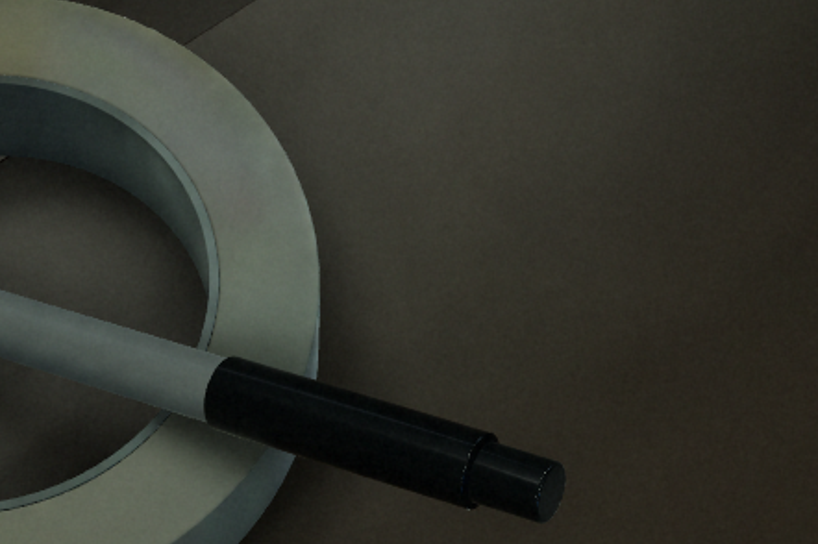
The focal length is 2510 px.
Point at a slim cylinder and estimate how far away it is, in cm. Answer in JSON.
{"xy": [50, 350], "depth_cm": 39.9}
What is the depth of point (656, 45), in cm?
46.4
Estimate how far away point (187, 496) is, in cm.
39.4
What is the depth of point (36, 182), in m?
0.443
